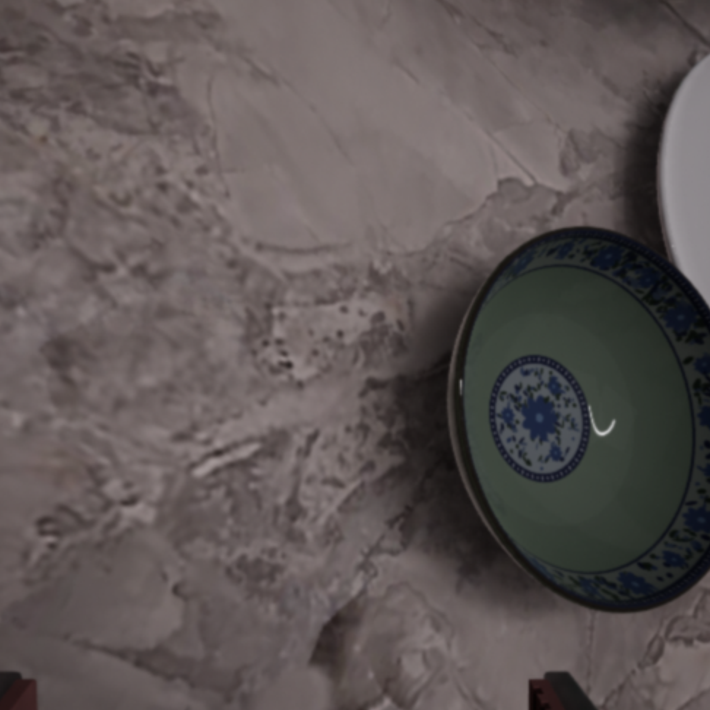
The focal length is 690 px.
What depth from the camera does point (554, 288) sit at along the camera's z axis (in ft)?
1.03

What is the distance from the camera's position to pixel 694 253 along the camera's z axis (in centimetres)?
38.3

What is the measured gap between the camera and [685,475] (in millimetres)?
320

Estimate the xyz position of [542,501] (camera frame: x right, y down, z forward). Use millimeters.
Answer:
(83, 65, 311)

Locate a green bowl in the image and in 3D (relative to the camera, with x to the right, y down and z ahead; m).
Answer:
[580,386], at (0.108, 0.015, 0.336)

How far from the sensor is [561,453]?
326 millimetres

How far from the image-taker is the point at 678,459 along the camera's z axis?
0.32 m

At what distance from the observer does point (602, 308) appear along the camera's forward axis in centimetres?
32.6

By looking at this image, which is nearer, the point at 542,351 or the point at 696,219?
the point at 542,351

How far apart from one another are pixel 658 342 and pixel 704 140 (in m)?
0.15

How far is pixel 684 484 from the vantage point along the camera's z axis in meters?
0.32

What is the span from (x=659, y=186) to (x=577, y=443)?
138mm

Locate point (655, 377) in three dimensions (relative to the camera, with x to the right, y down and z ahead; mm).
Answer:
(142, 10, 333)

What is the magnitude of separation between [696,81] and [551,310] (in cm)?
17.6

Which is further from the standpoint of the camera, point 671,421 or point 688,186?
point 688,186

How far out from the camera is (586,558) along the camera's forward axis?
11.58 inches

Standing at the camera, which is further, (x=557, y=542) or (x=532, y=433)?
(x=532, y=433)
